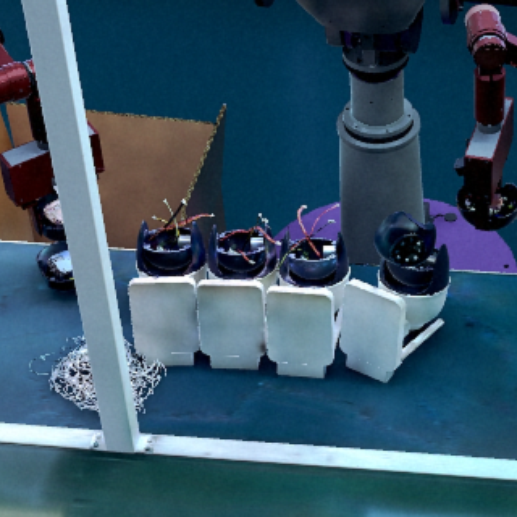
The distance of the cover near x=407, y=236 from the white housing near x=167, y=306 is about 0.4 m.
Measured across, the cover near x=407, y=236 comes to 0.1 m.
The camera is separated from the white base housing near x=320, y=293 by 3.0 m.
From where the picture was taken, the white housing near x=167, y=306 is about 3.0 m away.
